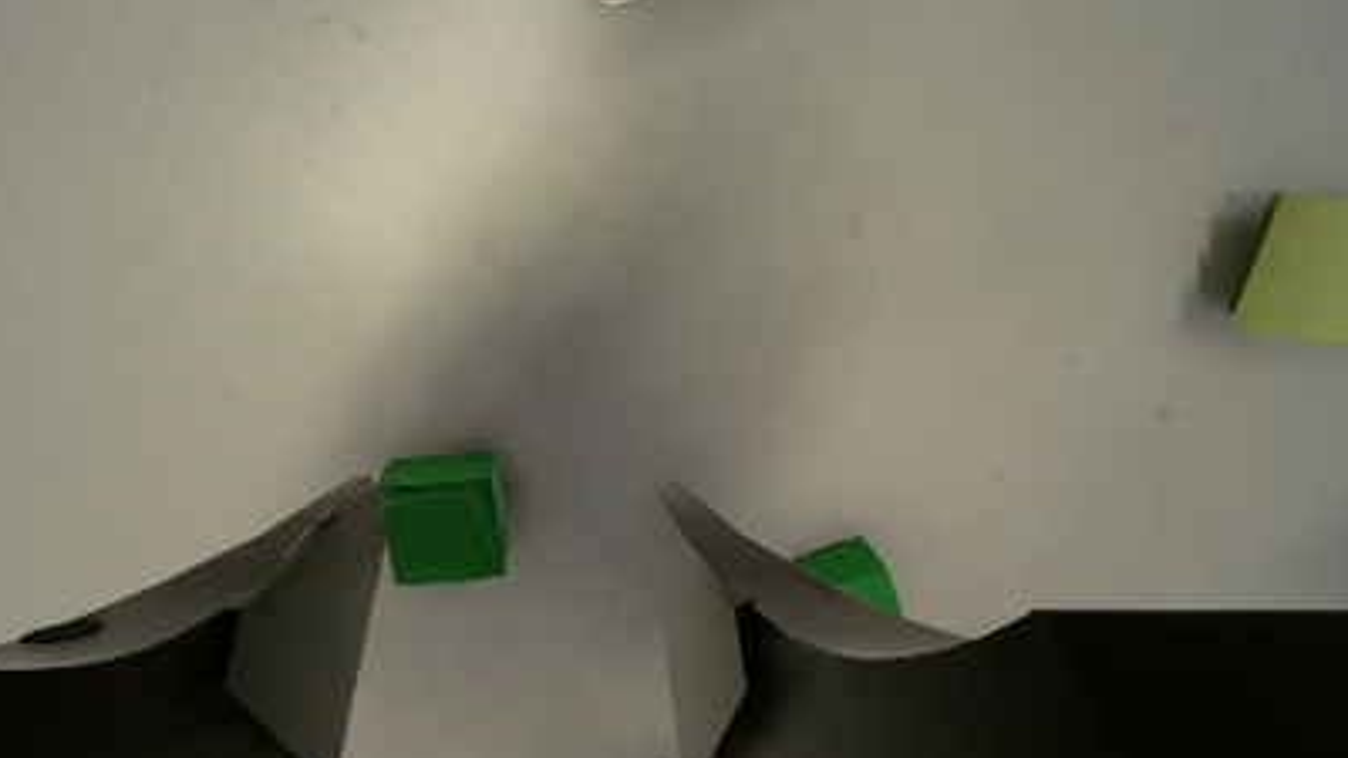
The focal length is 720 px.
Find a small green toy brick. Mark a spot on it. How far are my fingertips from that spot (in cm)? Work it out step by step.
Where the fingertips would meet: pixel (507, 477), depth ≈ 14.1 cm
Small green toy brick: pixel (433, 490), depth ≈ 19.6 cm
Forward = object depth - fingertip depth = 19.6 - 14.1 = 5.5 cm
Right of the fingertips ≈ -2.5 cm
Down from the fingertips ≈ 0.5 cm
Total distance = sqrt(forward^2 + right^2 + down^2) = sqrt(5.5^2 + (-2.5)^2 + 0.5^2) = 6.1 cm
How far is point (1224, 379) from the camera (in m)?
0.211
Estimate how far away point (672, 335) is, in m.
0.201
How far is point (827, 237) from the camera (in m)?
0.191
